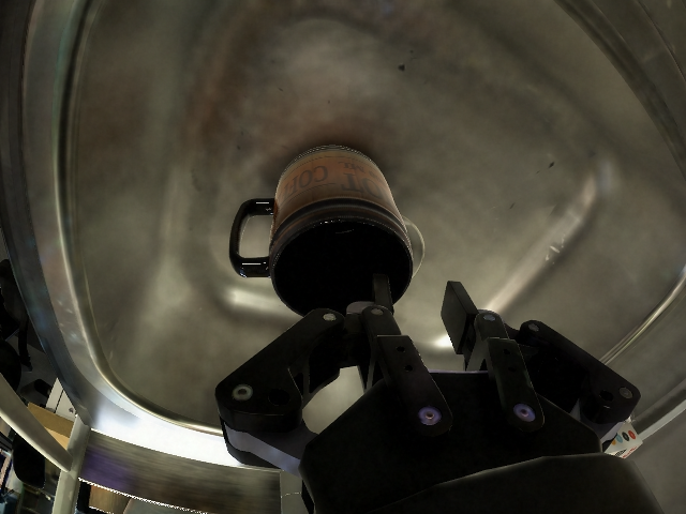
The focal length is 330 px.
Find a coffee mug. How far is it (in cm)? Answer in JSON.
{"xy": [321, 186], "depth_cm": 19.3}
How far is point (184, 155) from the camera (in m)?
0.224
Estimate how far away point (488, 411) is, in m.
0.078
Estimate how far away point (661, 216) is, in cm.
18.9
